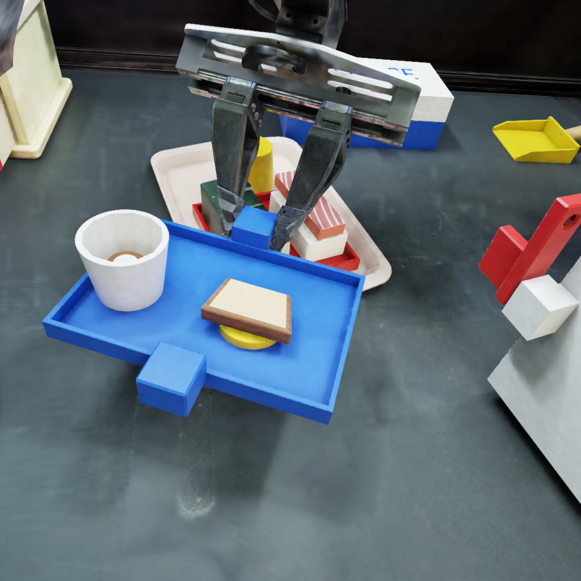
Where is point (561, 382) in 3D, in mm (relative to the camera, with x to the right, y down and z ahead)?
(146, 49, 259)

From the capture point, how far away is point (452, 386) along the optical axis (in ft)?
1.076

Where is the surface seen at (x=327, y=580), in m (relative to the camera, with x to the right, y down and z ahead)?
(0.018, 0.144, 0.240)

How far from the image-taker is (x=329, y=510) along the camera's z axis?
0.263 meters

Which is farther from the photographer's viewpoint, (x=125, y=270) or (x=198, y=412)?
(x=198, y=412)

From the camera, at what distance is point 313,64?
0.290m

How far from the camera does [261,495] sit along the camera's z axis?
0.867 ft

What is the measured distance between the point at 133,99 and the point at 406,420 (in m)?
0.456

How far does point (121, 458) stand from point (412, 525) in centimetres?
16.5

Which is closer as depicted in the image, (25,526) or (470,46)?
(25,526)

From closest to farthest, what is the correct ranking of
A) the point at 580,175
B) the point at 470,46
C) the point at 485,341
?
the point at 485,341 → the point at 580,175 → the point at 470,46

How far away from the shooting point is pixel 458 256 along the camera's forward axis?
42.2cm

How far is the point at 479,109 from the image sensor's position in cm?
62.9

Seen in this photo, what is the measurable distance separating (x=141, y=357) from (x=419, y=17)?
1.892 feet

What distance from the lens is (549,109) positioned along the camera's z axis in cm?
65.4

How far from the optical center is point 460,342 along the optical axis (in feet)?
1.165

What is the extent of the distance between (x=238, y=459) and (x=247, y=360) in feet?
0.219
